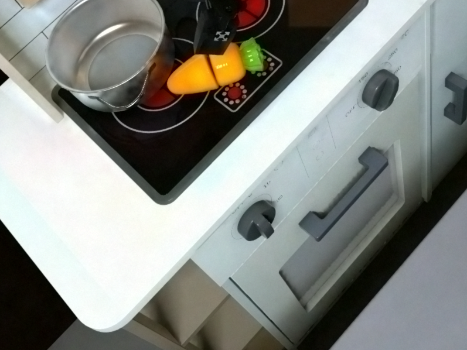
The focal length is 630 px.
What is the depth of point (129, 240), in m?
0.539
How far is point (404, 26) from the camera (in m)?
0.575
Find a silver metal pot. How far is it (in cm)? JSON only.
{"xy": [96, 64], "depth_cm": 64.3}
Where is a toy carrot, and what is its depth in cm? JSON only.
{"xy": [199, 75], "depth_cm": 56.0}
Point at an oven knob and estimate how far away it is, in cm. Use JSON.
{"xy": [386, 91], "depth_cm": 60.7}
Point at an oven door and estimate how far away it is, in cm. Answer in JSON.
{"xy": [323, 265], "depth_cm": 85.9}
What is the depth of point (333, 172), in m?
0.671
